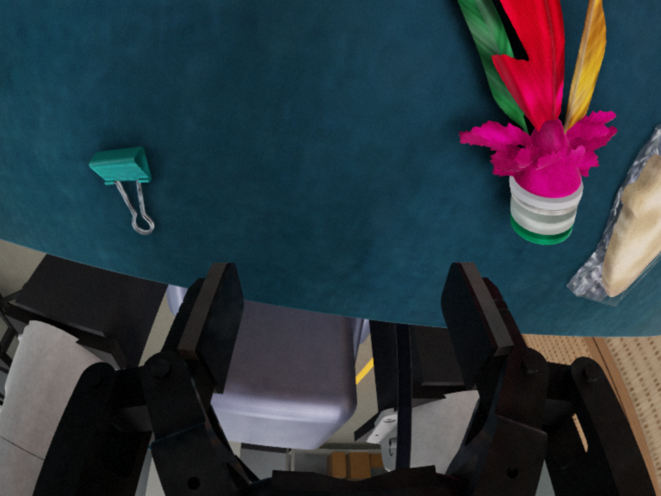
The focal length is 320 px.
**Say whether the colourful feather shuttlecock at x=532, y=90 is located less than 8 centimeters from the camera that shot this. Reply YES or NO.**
NO

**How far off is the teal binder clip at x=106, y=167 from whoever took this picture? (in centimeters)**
Approx. 13.8 centimeters

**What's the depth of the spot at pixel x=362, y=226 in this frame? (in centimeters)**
Approx. 18.3 centimeters

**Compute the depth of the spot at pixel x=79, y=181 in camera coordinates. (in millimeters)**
Approx. 154 millimeters

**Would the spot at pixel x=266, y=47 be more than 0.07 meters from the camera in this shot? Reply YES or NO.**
YES

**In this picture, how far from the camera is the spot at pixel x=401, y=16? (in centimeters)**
Approx. 10.8 centimeters

